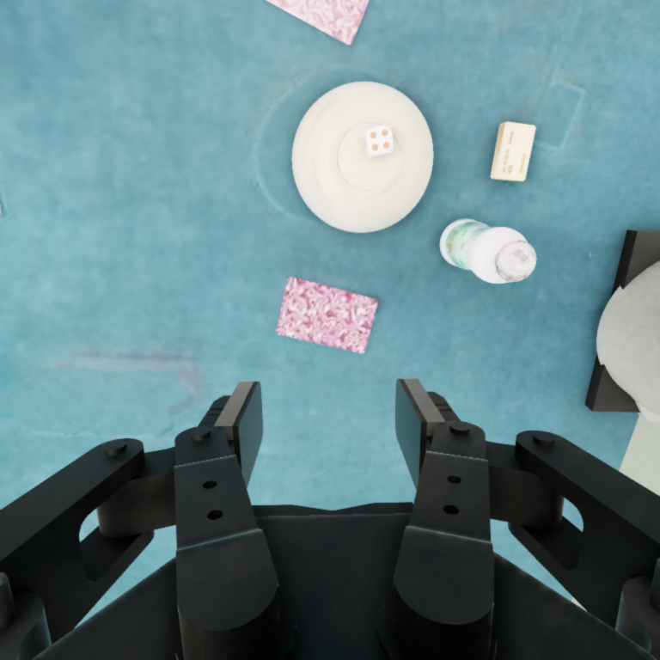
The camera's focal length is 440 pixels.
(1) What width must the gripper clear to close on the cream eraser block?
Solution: ~2.7 centimetres
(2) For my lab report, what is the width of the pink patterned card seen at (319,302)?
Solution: ~5.4 centimetres
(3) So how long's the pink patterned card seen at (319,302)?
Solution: ~8.5 centimetres
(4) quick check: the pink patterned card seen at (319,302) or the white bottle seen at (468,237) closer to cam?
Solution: the white bottle
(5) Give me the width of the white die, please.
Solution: ~1.9 centimetres
